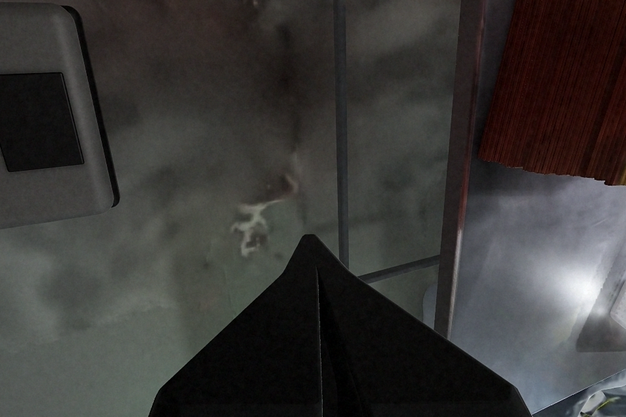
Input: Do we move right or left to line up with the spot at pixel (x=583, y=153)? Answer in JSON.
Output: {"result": "right"}
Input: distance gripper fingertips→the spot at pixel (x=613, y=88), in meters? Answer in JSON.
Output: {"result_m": 0.449}
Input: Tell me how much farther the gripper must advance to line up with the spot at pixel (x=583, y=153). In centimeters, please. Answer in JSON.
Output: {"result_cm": 28.6}
